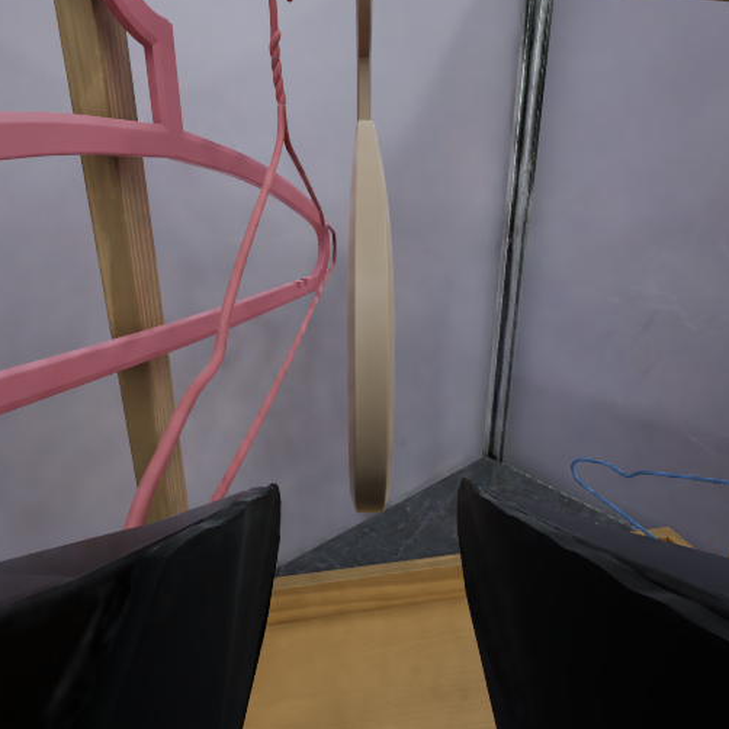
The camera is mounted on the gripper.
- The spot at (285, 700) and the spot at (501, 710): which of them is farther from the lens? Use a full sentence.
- Of the spot at (285, 700) and the spot at (501, 710), the more remote from the camera is the spot at (285, 700).
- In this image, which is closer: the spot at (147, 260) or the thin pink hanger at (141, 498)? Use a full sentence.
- In the comparison between the spot at (147, 260) and the thin pink hanger at (141, 498), the closer to the camera is the thin pink hanger at (141, 498).
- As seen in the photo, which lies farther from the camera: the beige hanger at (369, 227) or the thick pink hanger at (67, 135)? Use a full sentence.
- Between the beige hanger at (369, 227) and the thick pink hanger at (67, 135), the greater distance from the camera belongs to the thick pink hanger.
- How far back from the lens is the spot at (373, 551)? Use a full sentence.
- From the viewpoint of this photo, the spot at (373, 551) is 595 millimeters away.
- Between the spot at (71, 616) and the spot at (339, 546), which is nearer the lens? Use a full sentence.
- Of the spot at (339, 546) and the spot at (71, 616), the camera is closer to the spot at (71, 616).
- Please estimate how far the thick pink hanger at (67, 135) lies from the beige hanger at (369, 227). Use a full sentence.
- The real-world distance between the thick pink hanger at (67, 135) and the beige hanger at (369, 227) is approximately 169 millimeters.
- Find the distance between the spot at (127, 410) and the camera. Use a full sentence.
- The spot at (127, 410) has a depth from the camera of 251 millimeters.
